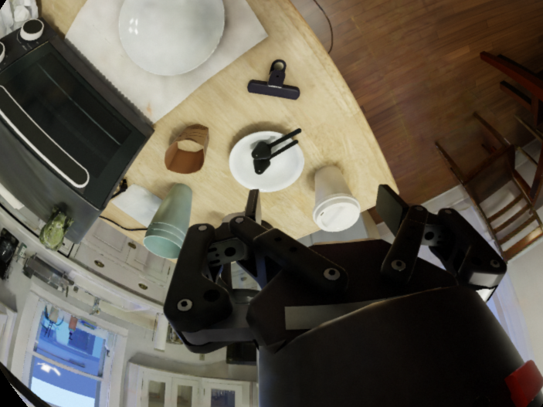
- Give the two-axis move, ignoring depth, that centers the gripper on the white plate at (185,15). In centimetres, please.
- Translate 16 centimeters left and 20 centimeters up.
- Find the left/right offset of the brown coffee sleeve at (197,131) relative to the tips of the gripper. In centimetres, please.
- Around 17 centimeters left.
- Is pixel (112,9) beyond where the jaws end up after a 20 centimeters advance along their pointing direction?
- Nope
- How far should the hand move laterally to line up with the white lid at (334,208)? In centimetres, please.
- My estimate is 7 centimeters right.
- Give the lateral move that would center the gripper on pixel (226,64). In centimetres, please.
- My estimate is 11 centimeters left.
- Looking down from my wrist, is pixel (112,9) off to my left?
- Yep
